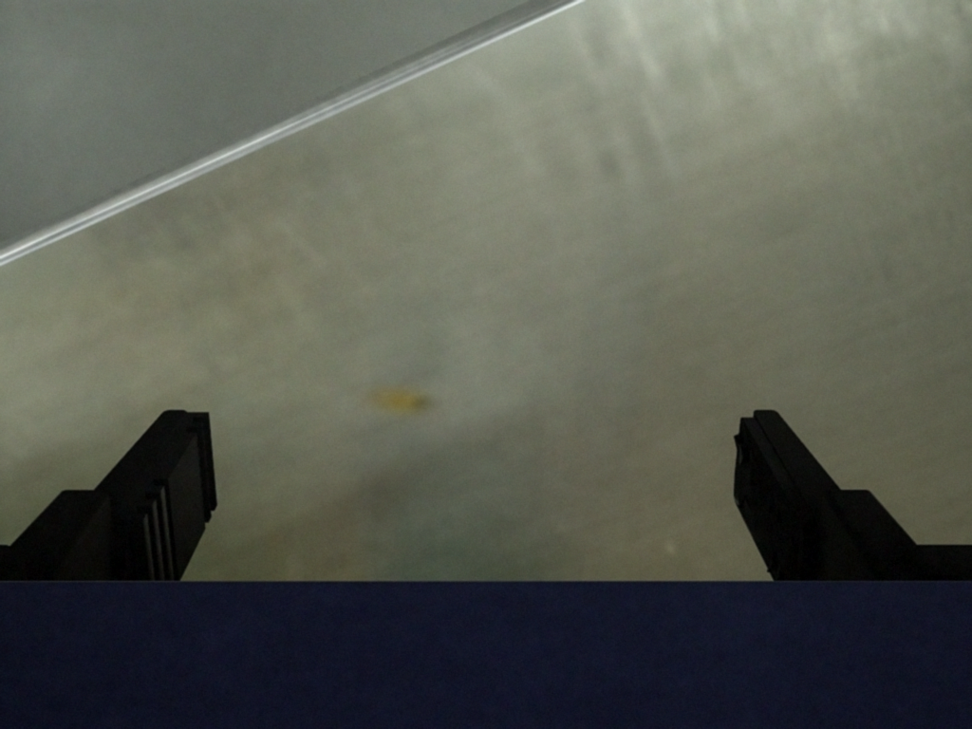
The gripper, to aim squarely at pixel x=451, y=554, must move in the image down.
In the gripper's forward direction, the gap from the tips to pixel x=936, y=531 measures 0.102 meters.
Looking through the wrist camera, the vertical separation between the gripper's forward line and pixel x=936, y=531 is 0.067 meters down.
Depth-wise, along the approach, pixel x=451, y=554 lies in front of the fingers by 0.102 meters.
Pixel x=396, y=337 lies roughly 0.104 meters from the fingertips.
With respect to the fingers, pixel x=936, y=531 is located on the right.
